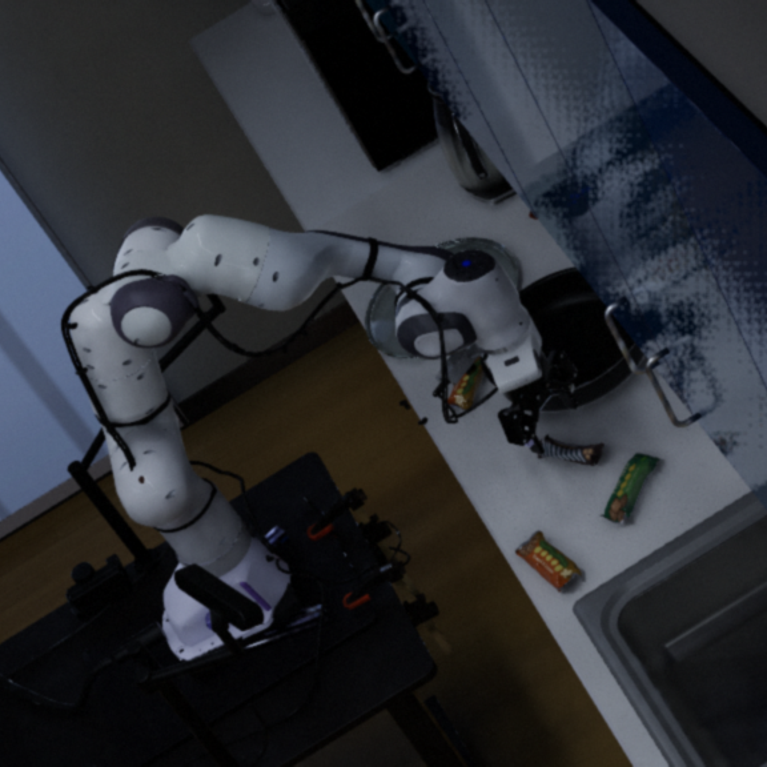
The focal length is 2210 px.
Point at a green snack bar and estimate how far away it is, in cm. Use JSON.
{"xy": [622, 490], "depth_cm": 316.9}
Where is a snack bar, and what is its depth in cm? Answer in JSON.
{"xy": [593, 457], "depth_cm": 325.3}
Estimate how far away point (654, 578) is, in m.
3.069
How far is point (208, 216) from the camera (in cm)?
301.9
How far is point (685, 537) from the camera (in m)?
3.085
